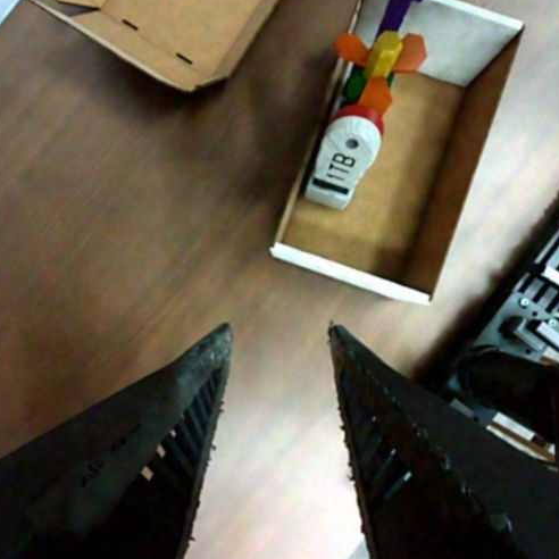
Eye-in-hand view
Input: If you measured from the camera, how much farther would the point at x=105, y=175 be than the usb stick at x=355, y=127, in mm?
Output: 125mm.
Input: Estimate the real-world distance between the usb stick at x=355, y=127 and the propeller at x=383, y=60. Measure in mm.
Output: 54mm.
Input: Report the depth value at the point at x=424, y=373. Measure in mm.
Output: 237mm.
Input: So is the point at x=424, y=30 further from the camera than 390mm, would you say?
Output: No.
